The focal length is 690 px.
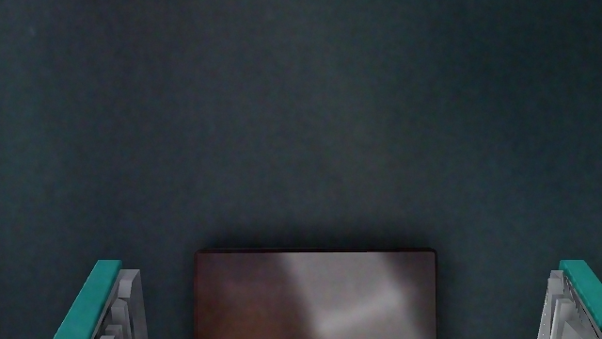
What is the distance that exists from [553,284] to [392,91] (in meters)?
0.063

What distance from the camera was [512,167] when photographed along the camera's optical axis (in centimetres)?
16.0

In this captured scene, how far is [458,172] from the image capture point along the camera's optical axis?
6.31 inches

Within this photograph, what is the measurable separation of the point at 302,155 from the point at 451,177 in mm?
35

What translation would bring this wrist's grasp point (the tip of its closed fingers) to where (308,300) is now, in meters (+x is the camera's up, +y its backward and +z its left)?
(-0.002, -0.028, 0.005)

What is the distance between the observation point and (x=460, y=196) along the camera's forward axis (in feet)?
0.525

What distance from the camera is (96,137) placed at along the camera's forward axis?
0.529 feet

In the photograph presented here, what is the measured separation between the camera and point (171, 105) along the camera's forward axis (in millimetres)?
161

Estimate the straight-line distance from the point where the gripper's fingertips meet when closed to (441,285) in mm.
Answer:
43

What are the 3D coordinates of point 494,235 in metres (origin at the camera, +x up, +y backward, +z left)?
(-0.015, -0.160, -0.044)

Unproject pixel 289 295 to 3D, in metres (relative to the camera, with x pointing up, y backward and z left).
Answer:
(-0.028, -0.153, 0.003)

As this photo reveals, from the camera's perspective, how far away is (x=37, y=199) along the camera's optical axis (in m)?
0.161

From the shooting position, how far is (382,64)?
0.161 meters

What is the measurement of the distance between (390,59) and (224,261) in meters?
0.060

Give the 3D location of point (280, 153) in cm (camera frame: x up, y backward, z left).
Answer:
(0.4, -16.1, 0.5)

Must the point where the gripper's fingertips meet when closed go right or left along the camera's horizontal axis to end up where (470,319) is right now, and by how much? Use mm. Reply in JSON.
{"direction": "right", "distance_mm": 32}

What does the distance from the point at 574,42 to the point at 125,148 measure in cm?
10.7

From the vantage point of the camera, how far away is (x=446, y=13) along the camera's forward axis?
16.2 cm

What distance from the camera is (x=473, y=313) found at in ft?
0.522

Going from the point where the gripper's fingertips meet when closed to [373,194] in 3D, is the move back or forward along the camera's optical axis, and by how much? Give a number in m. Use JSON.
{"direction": "forward", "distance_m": 0.036}

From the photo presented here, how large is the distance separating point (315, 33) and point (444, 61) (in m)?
0.031

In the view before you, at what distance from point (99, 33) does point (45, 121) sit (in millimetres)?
24
